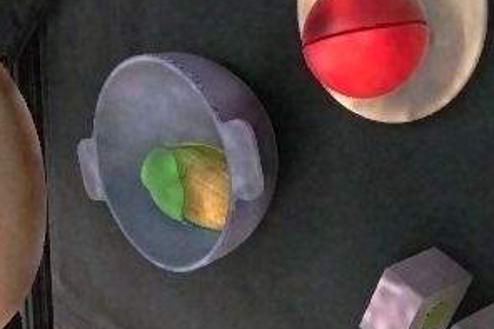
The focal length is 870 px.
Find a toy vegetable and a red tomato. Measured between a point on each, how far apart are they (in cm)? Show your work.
Toy vegetable: pixel (162, 184), depth ≈ 47.5 cm
Red tomato: pixel (384, 69), depth ≈ 35.0 cm
Gap across the image ≈ 9.7 cm
Depth gap = 47.5 - 35.0 = 12.5 cm
Distance = √(gap across the image² + depth gap²) = √(9.7² + 12.5²) = 15.8 cm
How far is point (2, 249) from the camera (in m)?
0.144
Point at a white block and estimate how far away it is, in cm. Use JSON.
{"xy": [403, 301], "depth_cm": 37.1}
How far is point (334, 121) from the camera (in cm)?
42.9
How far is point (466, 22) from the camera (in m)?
0.350
